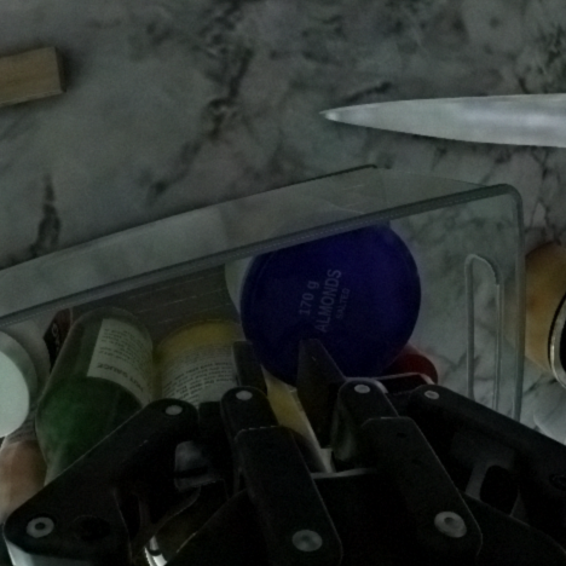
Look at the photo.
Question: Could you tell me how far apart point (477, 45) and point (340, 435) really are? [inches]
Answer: Point (477, 45) and point (340, 435) are 11 in apart.

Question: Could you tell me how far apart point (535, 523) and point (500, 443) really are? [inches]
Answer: Point (535, 523) and point (500, 443) are 1 in apart.

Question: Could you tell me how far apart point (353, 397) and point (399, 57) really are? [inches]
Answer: Point (353, 397) and point (399, 57) are 9 in apart.

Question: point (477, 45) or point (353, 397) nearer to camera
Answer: Weighing point (477, 45) against point (353, 397) for camera distance, the nearer is point (353, 397).

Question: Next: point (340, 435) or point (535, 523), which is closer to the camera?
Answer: Of point (535, 523) and point (340, 435), the one nearer the lens is point (535, 523).

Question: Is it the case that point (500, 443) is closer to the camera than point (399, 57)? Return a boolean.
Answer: True

